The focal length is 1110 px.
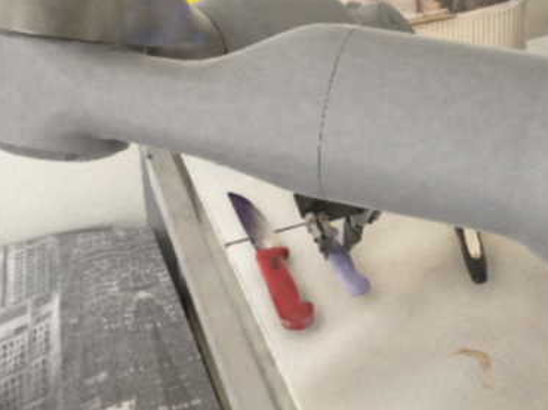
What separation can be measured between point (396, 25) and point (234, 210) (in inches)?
17.53

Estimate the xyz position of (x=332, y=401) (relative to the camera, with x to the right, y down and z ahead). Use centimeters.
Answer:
(5.3, 18.0, 100.9)

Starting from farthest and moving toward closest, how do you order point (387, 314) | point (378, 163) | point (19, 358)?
1. point (19, 358)
2. point (387, 314)
3. point (378, 163)

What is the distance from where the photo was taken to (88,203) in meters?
1.484

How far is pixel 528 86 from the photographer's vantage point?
1.625 ft

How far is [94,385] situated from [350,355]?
313mm

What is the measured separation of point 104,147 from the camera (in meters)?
0.579

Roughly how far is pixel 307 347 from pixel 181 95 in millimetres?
576

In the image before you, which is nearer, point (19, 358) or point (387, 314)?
point (387, 314)

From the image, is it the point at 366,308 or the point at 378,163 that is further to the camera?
the point at 366,308

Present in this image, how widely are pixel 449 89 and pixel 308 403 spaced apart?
0.562 m

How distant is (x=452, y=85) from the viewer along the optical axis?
19.75 inches

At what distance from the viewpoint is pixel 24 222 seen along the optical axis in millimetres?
1471

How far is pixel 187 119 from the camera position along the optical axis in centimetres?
53.4

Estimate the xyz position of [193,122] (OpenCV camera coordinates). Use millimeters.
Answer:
(-39, -40, 534)

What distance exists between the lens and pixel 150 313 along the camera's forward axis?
1306 mm

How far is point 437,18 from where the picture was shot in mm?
1202

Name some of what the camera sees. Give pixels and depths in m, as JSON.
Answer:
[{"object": "purple handled knife", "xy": [344, 268], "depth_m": 1.113}, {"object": "red handled knife", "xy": [296, 311], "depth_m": 1.083}]
